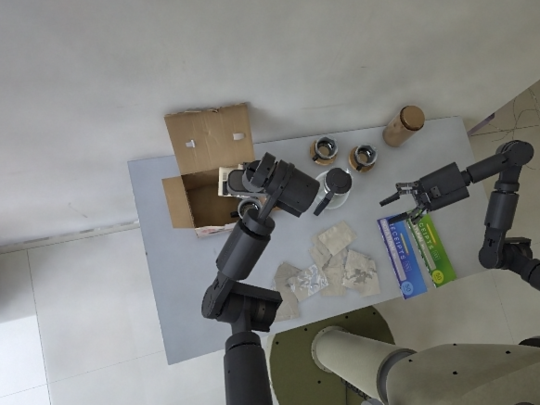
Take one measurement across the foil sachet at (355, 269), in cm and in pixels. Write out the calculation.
Actual span: about 12.1 cm
Endpoints: (351, 289), (359, 253)
Span in the image = sqrt((359 - 351)^2 + (289 - 253)^2) = 37 px
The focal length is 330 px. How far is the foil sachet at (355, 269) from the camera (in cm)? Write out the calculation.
Distance from the camera = focal length * actual span / span in the image = 330 * 12.1 / 37 = 107.9 cm
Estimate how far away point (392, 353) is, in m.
0.84
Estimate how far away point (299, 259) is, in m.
1.06
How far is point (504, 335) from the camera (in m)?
2.03
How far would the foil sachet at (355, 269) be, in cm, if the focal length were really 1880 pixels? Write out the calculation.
Distance from the camera = focal length * actual span / span in the image = 1880 * 12.1 / 37 = 614.8 cm
